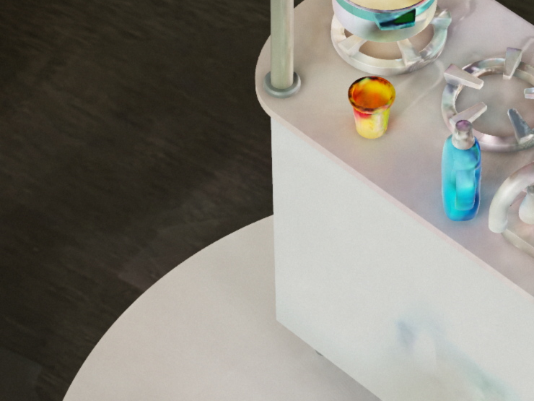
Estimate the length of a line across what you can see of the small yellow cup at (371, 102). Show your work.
Real size: about 7.0 cm
Opposite edges: (371, 75), (371, 138)
Size in pixels = 138 - 75 = 63 px
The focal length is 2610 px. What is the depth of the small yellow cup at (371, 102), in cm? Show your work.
Distance = focal length * real size / size in pixels = 2610 * 7.0 / 63 = 290.0 cm
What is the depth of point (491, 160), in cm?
286.7
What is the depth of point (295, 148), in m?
2.924
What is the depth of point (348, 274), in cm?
300.6
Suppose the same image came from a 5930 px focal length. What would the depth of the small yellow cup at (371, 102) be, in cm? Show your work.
Distance = focal length * real size / size in pixels = 5930 * 7.0 / 63 = 658.9 cm
